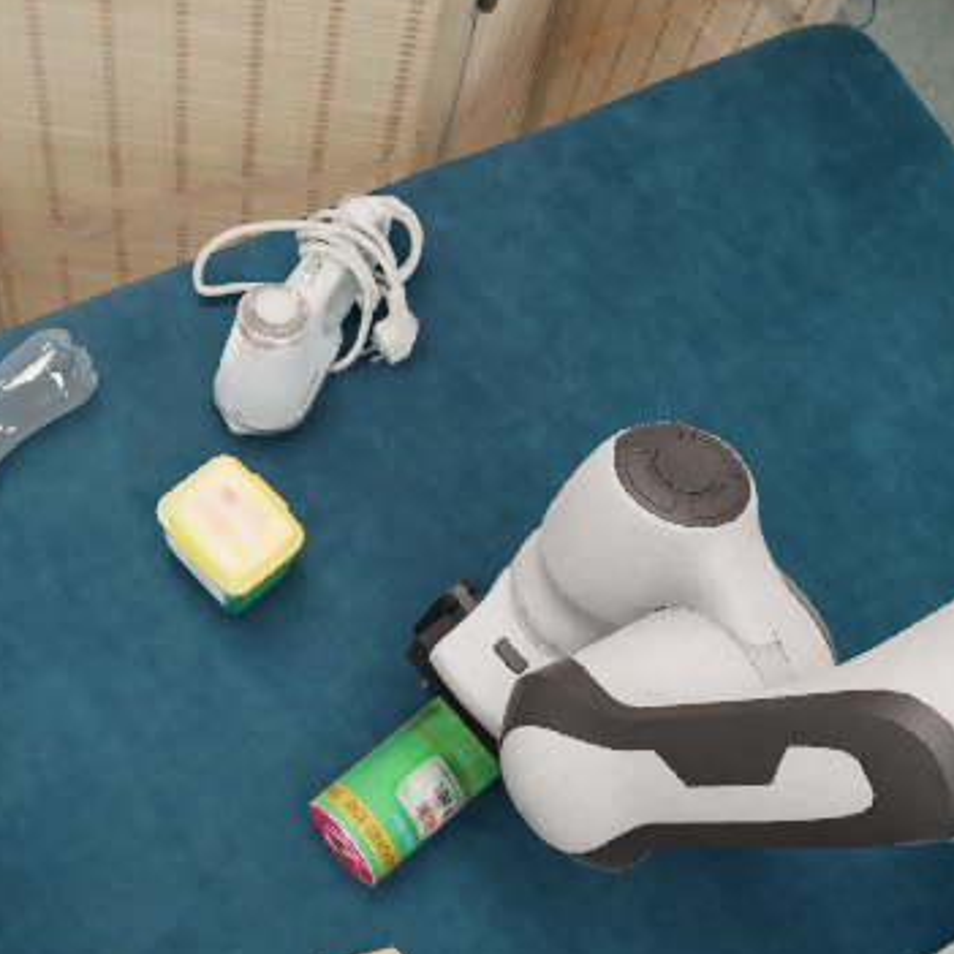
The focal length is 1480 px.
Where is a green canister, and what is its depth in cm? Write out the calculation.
Pixel: (387, 784)
Opposite edges: (370, 754), (434, 829)
Span in the image = sqrt((434 - 370)^2 + (829 - 754)^2) = 99 px
Real span ≈ 6.2 cm
Distance = focal length * real span / span in the image = 1480 * 6.2 / 99 = 92.7 cm
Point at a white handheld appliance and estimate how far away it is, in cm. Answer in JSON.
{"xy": [286, 390], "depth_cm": 107.0}
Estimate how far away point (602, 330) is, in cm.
119.7
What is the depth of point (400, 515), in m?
1.099
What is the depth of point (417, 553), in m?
1.086
